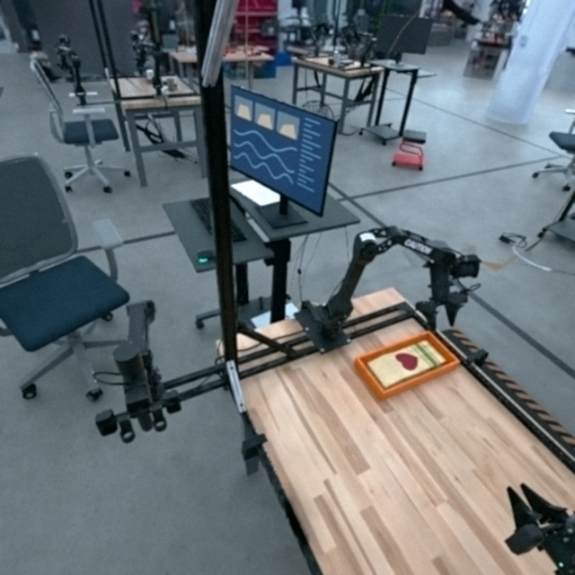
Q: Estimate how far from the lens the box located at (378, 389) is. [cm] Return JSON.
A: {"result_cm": 115.0}
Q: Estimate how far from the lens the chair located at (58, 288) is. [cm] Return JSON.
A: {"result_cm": 186.0}
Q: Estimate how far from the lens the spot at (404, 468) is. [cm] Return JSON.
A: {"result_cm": 100.4}
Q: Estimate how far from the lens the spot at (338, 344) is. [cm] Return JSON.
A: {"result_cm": 129.6}
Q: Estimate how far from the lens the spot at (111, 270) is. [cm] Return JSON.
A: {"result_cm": 201.3}
